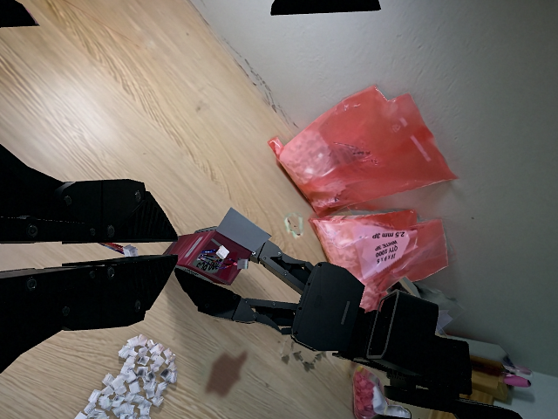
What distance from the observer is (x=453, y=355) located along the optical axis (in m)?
0.275

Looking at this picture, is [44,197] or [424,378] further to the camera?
[424,378]

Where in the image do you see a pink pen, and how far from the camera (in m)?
(517, 382), 0.598 m

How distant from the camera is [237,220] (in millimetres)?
277

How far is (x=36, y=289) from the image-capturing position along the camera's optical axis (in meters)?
0.093

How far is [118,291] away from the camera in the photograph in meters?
0.135

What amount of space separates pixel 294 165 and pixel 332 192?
0.073 metres

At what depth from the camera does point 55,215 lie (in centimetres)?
11.1

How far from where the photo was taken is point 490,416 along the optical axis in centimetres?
26.8

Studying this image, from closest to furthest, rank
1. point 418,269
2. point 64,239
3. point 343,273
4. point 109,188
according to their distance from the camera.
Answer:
point 64,239 < point 109,188 < point 343,273 < point 418,269

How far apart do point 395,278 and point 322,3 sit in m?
0.483

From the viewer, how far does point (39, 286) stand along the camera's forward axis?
0.310 ft

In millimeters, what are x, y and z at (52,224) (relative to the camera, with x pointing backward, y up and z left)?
(-100, -5, 71)

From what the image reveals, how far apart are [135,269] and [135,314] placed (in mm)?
21

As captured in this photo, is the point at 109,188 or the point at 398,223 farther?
the point at 398,223

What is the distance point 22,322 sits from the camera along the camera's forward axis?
0.315ft

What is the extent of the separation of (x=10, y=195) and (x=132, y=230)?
0.055 metres

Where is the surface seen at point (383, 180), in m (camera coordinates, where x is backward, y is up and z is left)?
(-0.447, 0.041, -0.145)
